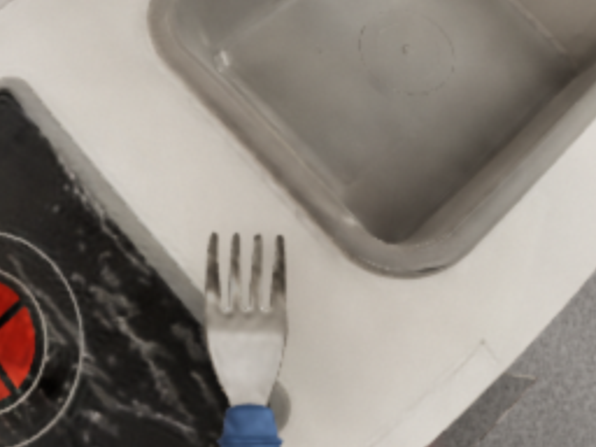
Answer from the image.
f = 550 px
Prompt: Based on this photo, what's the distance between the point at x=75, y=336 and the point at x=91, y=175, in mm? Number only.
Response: 64

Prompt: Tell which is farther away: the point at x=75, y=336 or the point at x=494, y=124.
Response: point at x=494, y=124

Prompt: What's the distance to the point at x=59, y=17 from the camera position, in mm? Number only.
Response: 232

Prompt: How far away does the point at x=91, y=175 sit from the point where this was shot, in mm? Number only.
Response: 211

